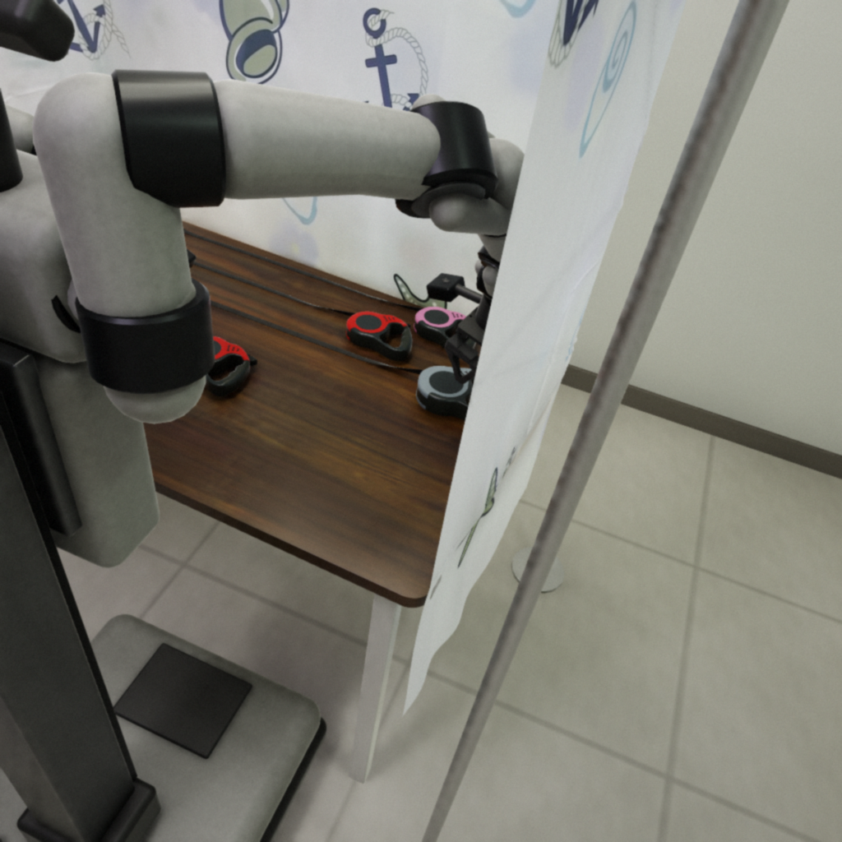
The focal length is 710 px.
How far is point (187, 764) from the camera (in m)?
1.226
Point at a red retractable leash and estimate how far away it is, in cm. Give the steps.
Position in the image: (375, 338)
Endpoints: (347, 319), (411, 346)
Size in pixels = sqrt((411 - 347)**2 + (346 - 319)**2) = 69 px
Physical size ~ 12.5 cm
Distance = focal length * physical size / size in pixels = 710 * 12.5 / 69 = 128.6 cm
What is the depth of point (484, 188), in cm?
59.8
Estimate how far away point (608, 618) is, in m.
1.785
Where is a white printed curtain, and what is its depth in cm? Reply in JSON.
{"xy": [599, 152], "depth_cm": 74.6}
